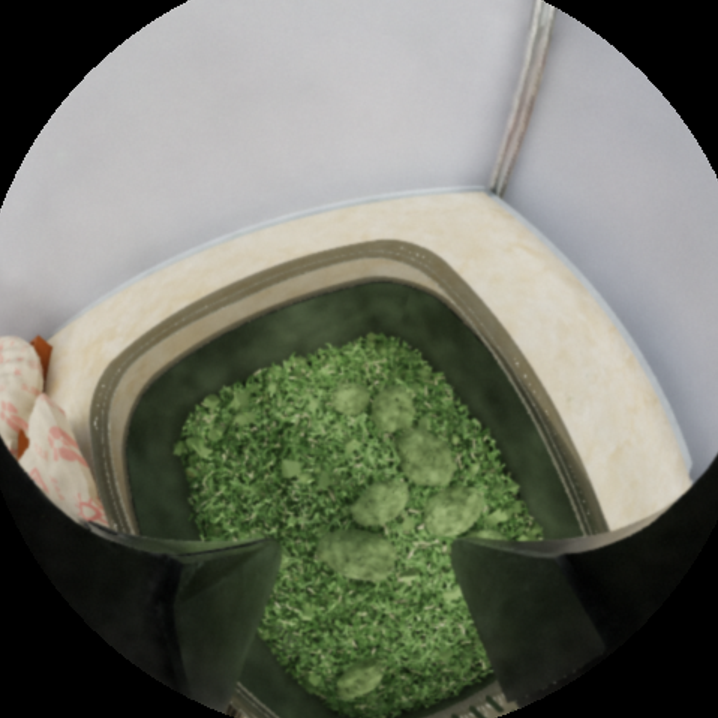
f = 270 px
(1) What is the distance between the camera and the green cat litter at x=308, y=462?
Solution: 18.0 centimetres.
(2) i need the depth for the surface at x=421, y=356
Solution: It's roughly 22.0 centimetres from the lens.
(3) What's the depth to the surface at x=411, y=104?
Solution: It's 25.7 centimetres away.
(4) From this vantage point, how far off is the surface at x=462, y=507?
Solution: The depth is 15.1 centimetres.
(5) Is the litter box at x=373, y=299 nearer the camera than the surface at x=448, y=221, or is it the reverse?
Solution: The litter box at x=373, y=299 is in front.
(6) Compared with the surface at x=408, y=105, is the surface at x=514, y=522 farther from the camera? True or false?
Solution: False
